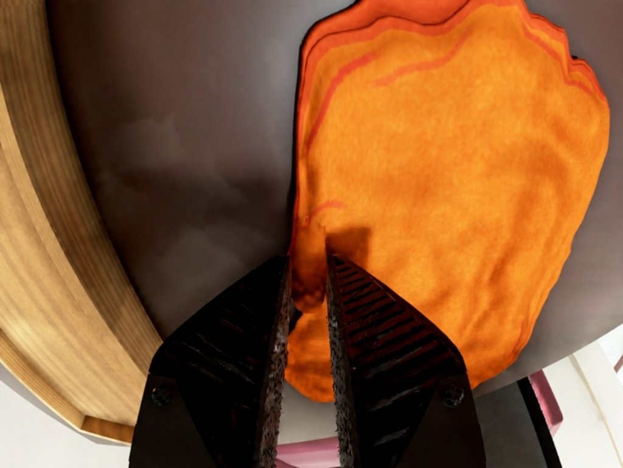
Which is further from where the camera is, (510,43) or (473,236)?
(473,236)

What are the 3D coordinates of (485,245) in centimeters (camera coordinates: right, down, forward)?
(6.2, 0.4, 10.4)

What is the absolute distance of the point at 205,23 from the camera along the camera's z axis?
0.228 feet

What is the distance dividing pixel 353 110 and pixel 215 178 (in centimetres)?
4.7

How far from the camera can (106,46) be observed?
0.070m

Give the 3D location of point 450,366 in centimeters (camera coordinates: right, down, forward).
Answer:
(3.1, 2.9, 6.3)

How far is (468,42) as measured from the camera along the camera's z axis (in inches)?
2.64

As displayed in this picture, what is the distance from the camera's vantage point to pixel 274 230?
10.8 cm

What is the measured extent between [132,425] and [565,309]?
33.3 centimetres

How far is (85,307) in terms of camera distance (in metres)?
0.097

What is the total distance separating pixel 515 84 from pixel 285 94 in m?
0.066

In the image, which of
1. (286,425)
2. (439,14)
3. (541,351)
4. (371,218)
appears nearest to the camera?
(439,14)

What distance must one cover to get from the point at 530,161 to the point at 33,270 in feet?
0.674

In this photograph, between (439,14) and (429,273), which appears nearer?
(439,14)

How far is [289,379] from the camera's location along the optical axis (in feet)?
0.522

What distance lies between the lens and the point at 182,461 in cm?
4.4

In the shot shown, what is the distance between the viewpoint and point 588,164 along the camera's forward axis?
0.086 m
